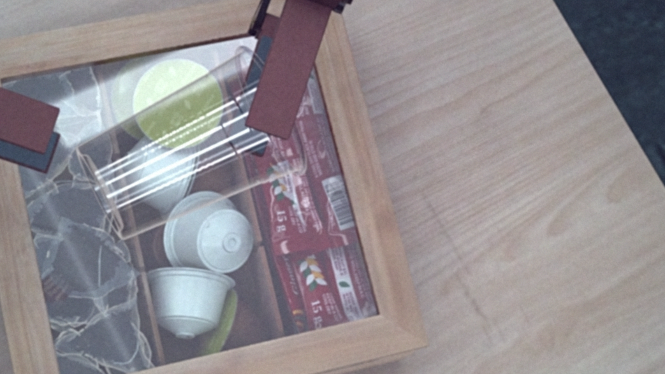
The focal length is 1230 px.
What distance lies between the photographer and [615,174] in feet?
2.749

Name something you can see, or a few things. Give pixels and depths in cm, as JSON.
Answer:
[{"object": "clear plastic cup", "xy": [147, 165], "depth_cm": 55.8}]

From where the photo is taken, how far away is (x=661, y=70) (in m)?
1.602

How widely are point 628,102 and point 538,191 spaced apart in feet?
2.636

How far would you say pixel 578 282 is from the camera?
81.5cm

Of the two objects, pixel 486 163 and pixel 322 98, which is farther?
pixel 486 163

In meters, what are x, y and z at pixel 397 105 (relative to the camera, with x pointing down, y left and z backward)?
(-0.055, -0.044, -0.828)

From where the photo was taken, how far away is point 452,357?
0.791m

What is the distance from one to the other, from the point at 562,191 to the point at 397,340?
7.63 inches

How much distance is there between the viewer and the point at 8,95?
0.520 metres

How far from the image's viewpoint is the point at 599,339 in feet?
2.651

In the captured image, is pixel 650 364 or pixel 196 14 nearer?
pixel 196 14

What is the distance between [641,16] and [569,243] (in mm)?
874

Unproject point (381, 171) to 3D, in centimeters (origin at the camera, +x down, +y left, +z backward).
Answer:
(-0.9, -2.9, -72.5)

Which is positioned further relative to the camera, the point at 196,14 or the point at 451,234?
the point at 451,234

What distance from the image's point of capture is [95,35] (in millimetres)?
720

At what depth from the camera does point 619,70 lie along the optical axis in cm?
159.4

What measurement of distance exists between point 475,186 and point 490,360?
116 mm
